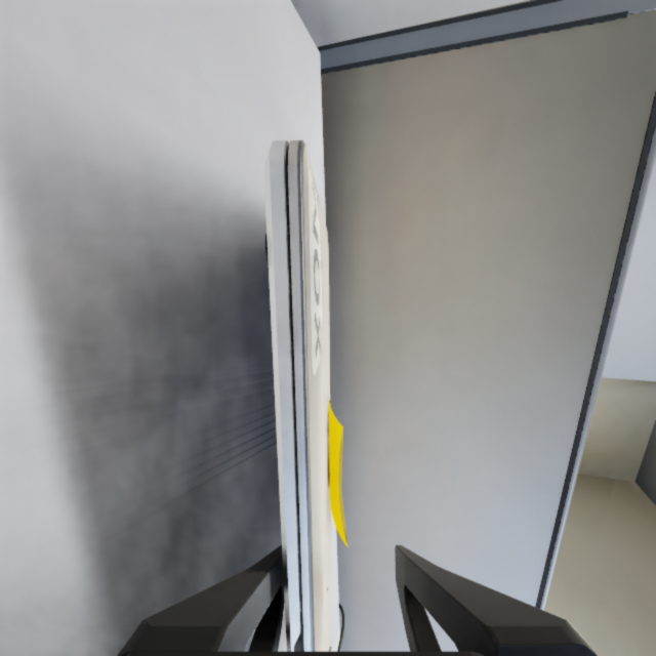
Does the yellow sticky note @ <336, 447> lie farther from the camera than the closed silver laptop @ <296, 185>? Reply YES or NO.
YES
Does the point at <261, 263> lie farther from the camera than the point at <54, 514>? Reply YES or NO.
YES
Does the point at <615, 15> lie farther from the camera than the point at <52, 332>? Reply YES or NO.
YES
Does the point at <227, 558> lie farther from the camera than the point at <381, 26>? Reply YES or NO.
NO
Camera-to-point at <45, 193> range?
The point at <45, 193> appears at a camera distance of 77 millimetres.
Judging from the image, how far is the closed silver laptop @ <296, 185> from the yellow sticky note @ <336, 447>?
The distance of the closed silver laptop @ <296, 185> from the yellow sticky note @ <336, 447> is about 151 millimetres.
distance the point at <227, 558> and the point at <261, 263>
The point at <261, 263> lies at a distance from the point at <227, 558> of about 164 millimetres.
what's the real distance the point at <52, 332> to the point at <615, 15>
Taking depth into account, the point at <52, 332> and the point at <615, 15> are 404 millimetres apart.
